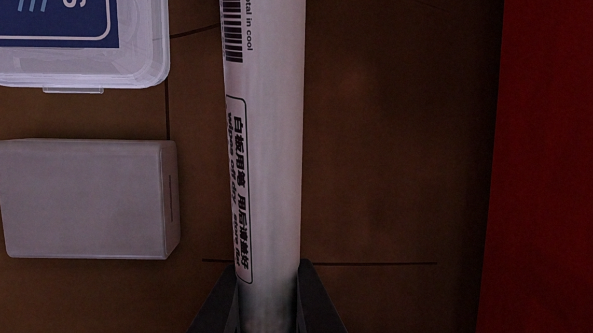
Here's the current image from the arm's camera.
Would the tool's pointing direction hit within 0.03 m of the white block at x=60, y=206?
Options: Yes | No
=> No
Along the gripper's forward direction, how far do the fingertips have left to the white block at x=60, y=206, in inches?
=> 0.7 in
